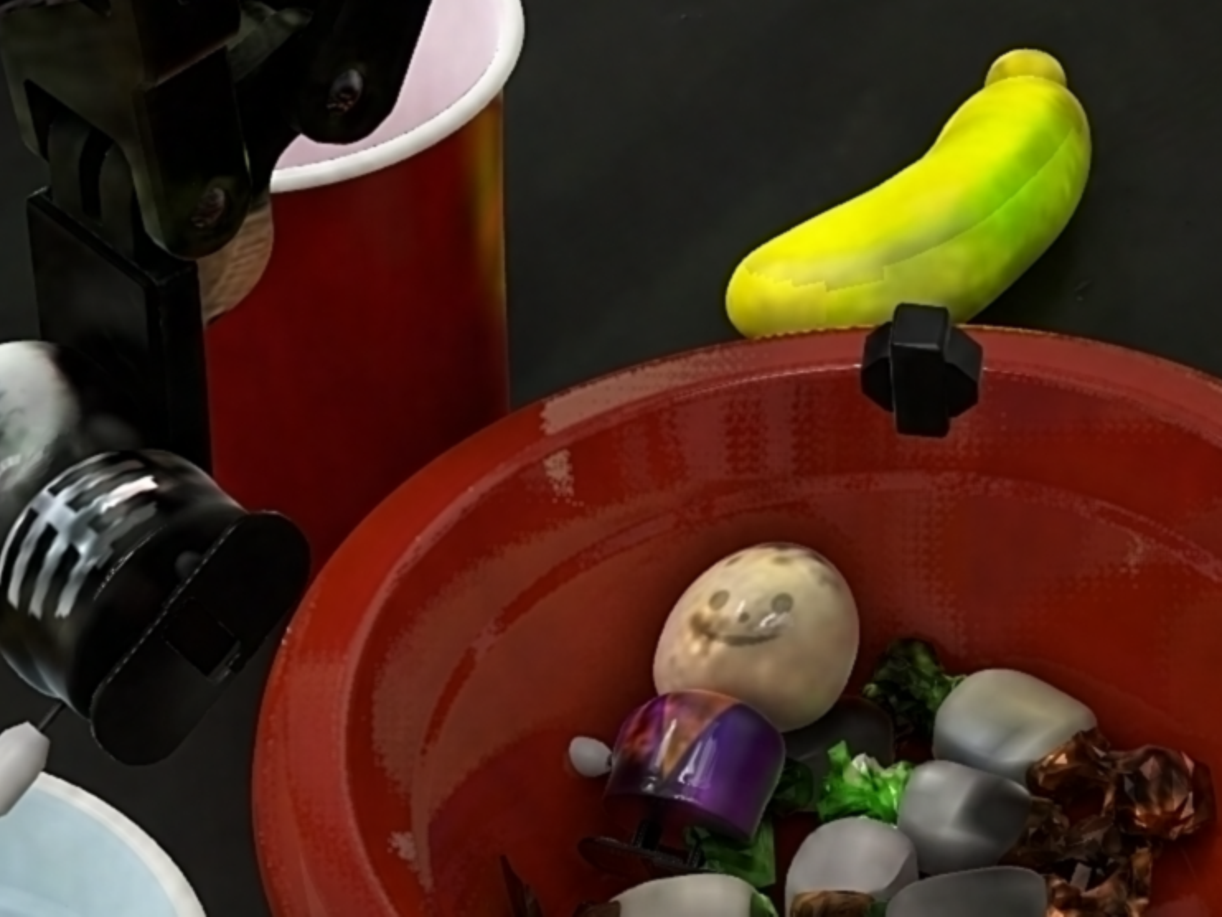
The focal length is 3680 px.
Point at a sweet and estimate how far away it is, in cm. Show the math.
Location: (973, 723)
Opposite edges: (872, 674), (1217, 807)
Size in the image = sqrt((1217 - 872)**2 + (807 - 674)**2) = 370 px
Physical size ~ 5.8 cm
Depth = focal length * physical size / size in the image = 3680 * 5.8 / 370 = 57.7 cm
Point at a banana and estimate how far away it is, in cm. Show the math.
Location: (1018, 208)
Opposite edges: (886, 181), (984, 306)
Size in the image = sqrt((984 - 886)**2 + (306 - 181)**2) = 159 px
Physical size ~ 2.8 cm
Depth = focal length * physical size / size in the image = 3680 * 2.8 / 159 = 64.8 cm
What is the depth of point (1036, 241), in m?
0.658
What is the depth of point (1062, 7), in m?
0.743
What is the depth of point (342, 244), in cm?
56.5
